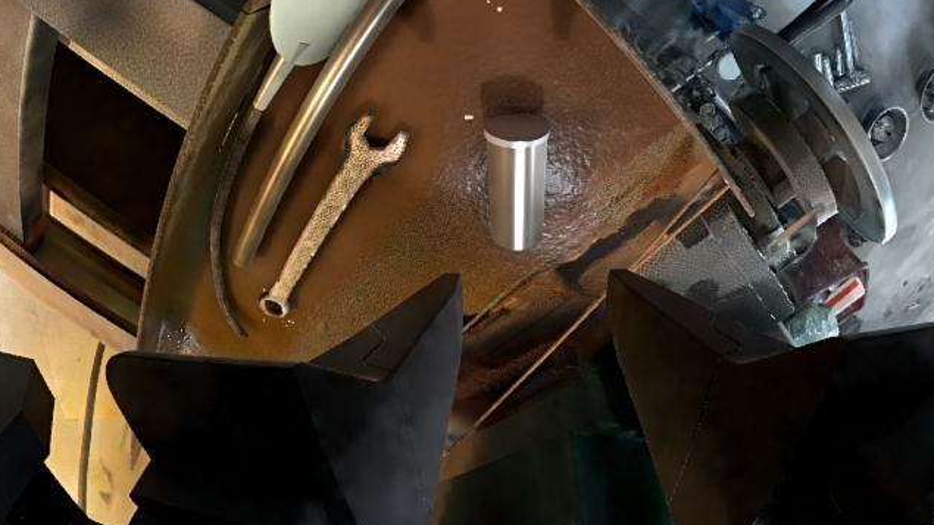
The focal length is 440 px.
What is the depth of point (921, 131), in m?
0.966
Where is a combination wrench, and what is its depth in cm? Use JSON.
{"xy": [344, 186], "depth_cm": 15.4}
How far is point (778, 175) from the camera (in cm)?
23.2
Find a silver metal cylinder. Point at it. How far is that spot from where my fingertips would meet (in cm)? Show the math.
Where the fingertips would meet: pixel (535, 291), depth: about 11.0 cm
Silver metal cylinder: pixel (519, 143), depth: about 13.0 cm
Ahead = object depth - fingertip depth = 13.0 - 11.0 = 2.0 cm
Right of the fingertips: about -0.4 cm
Down from the fingertips: about -4.4 cm
Straight-line distance = sqrt(ahead^2 + right^2 + down^2) = sqrt(2.0^2 + (-0.4)^2 + (-4.4)^2) = 4.8 cm
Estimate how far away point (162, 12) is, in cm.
10.9
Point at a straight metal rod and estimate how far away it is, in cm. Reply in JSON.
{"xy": [384, 5], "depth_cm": 10.7}
